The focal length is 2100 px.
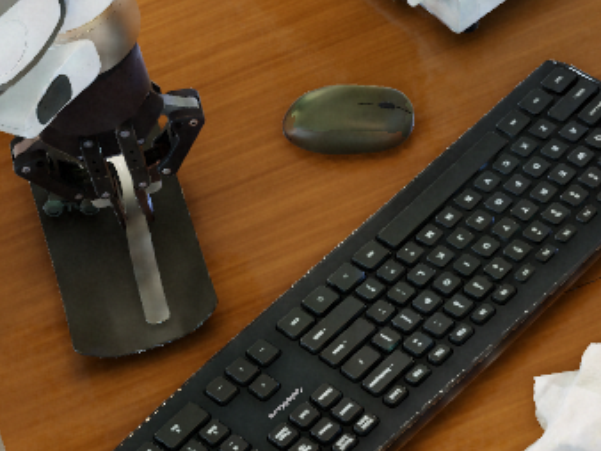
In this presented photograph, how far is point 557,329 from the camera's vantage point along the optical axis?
4.449 ft

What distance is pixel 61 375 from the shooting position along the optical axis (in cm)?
140.0

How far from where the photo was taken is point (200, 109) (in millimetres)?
1379

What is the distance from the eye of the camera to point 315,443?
1.310 m

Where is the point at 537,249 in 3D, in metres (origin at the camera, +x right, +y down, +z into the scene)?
(0.154, 0.016, 1.372)

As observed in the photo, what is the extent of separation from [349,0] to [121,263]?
0.915ft

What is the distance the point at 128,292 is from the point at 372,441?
0.732 feet

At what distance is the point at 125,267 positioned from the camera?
4.740 ft

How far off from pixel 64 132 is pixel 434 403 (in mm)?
290

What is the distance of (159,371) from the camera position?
138.8 cm

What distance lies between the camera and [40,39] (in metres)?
1.194

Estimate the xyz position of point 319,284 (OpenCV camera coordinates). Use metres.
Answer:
(0.012, 0.039, 1.394)

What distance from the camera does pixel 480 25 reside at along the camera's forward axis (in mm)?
1530
